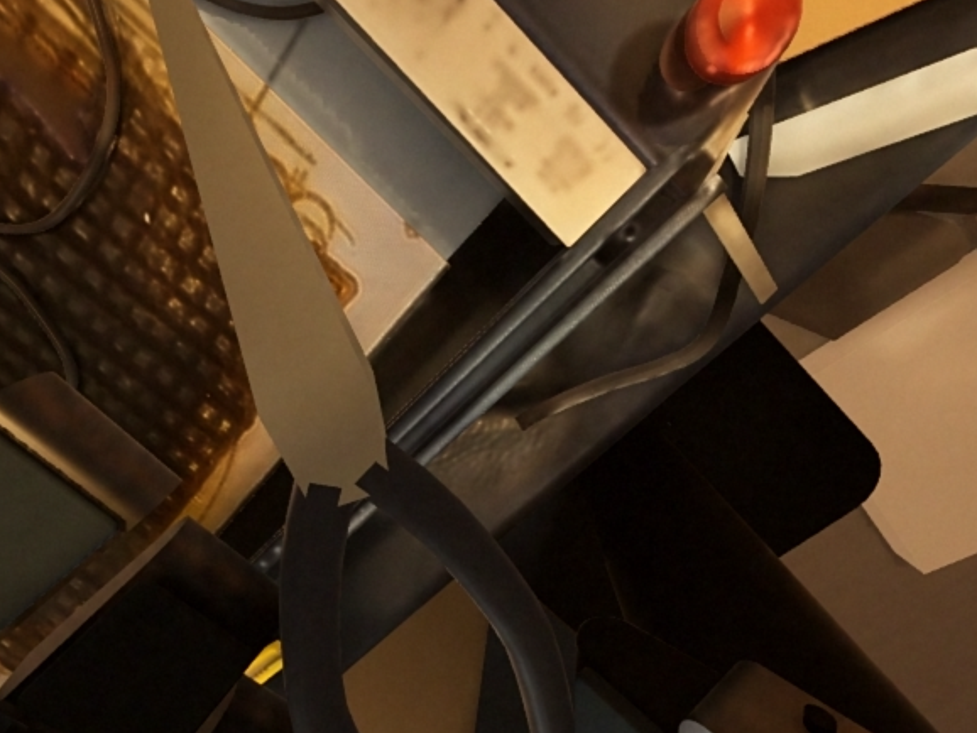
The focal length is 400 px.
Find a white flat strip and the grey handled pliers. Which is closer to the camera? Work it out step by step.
White flat strip: pixel (873, 129), depth ≈ 15.9 cm
Grey handled pliers: pixel (337, 456), depth ≈ 5.9 cm
Comparison: 5.9 < 15.9
Closer: grey handled pliers
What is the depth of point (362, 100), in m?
0.173
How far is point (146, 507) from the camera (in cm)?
5.8
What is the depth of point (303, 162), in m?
0.179
